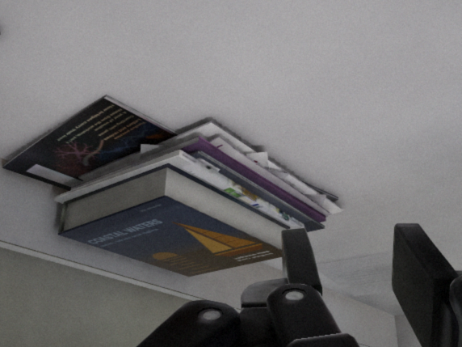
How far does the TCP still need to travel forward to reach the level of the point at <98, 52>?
388 millimeters
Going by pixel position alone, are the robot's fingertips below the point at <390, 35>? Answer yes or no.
Yes
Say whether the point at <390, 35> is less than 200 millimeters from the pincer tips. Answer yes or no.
No
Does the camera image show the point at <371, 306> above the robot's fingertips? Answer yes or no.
No
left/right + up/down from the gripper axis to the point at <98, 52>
159 millimeters to the left / 21 millimeters up
